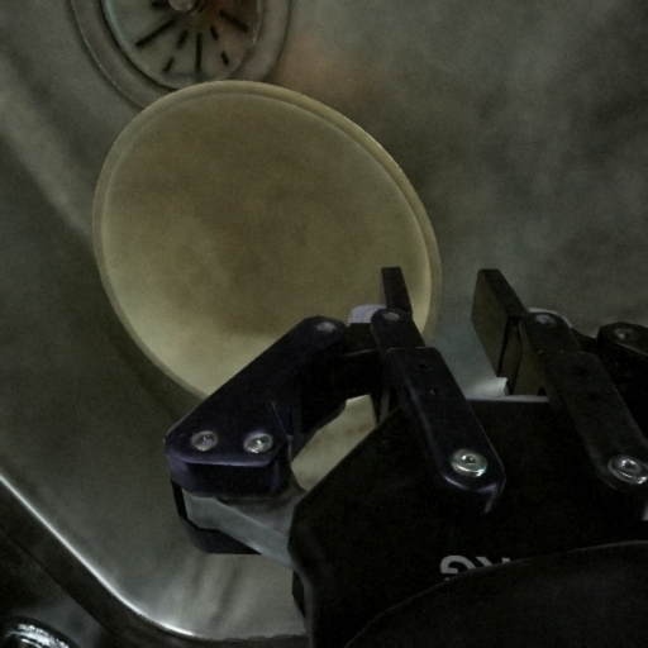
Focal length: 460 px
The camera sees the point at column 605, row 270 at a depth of 8.9 in.
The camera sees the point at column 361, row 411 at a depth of 11.7 in.
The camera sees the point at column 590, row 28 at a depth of 7.3 in.
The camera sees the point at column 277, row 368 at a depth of 4.1 in.
